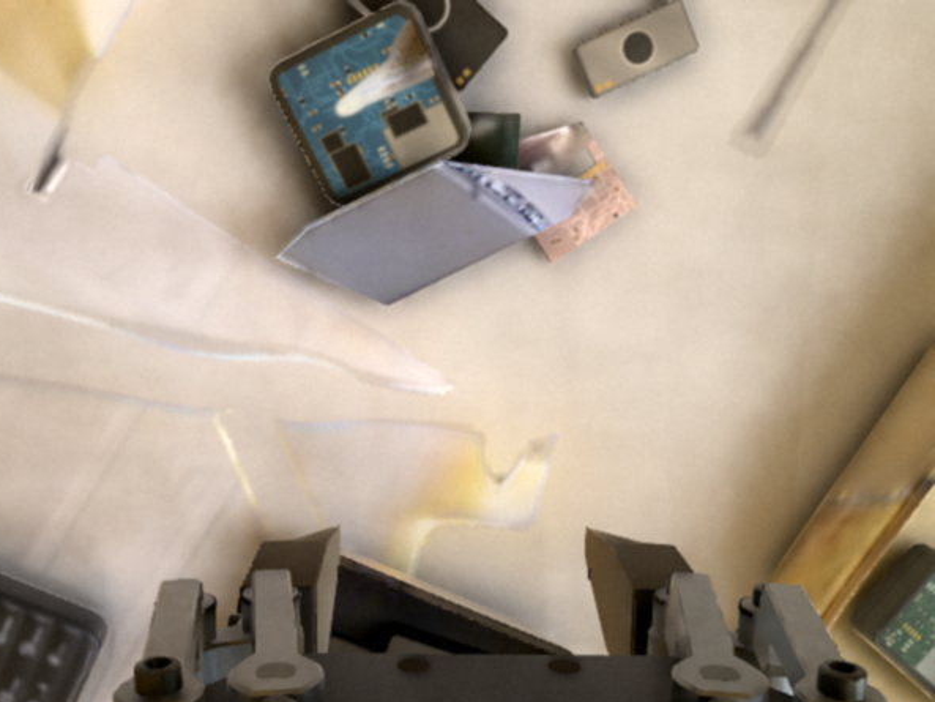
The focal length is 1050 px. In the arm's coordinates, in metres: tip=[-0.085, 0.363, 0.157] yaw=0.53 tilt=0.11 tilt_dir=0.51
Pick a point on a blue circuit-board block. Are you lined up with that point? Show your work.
Blue circuit-board block: pixel (372, 82)
Going straight down, the gripper lands at: (426, 466)
Offset right in the picture ≈ -0.017 m
Offset up in the picture ≈ 0.102 m
Picture right, in the arm's axes = (cos(yaw), sin(yaw)) = (cos(0.53), sin(0.53)) = (0.863, 0.506)
Picture up, in the arm's axes = (-sin(yaw), cos(yaw)) = (-0.506, 0.863)
Move = offset right × picture right + offset up × picture up = -0.017 × (0.863, 0.506) + 0.102 × (-0.506, 0.863) = (-0.066, 0.079) m
New position = tip + move = (-0.085, 0.363) + (-0.066, 0.079) = (-0.151, 0.442) m
Distance to move = √((-0.066)² + 0.079²) = 0.103 m
Lined up (within 0.02 m)? 0.103 ≥ 0.02, so no
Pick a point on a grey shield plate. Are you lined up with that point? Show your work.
Grey shield plate: pixel (481, 202)
Going straight down, the gripper lands at: (426, 466)
Offset right in the picture ≈ 0.012 m
Offset up in the picture ≈ 0.073 m
Picture right, in the arm's axes = (cos(yaw), sin(yaw)) = (cos(0.53), sin(0.53)) = (0.863, 0.506)
Picture up, in the arm's axes = (-sin(yaw), cos(yaw)) = (-0.506, 0.863)
Move = offset right × picture right + offset up × picture up = 0.012 × (0.863, 0.506) + 0.073 × (-0.506, 0.863) = (-0.027, 0.069) m
New position = tip + move = (-0.085, 0.363) + (-0.027, 0.069) = (-0.112, 0.432) m
Distance to move = √((-0.027)² + 0.069²) = 0.074 m
Lined up (within 0.02 m)? 0.074 ≥ 0.02, so no
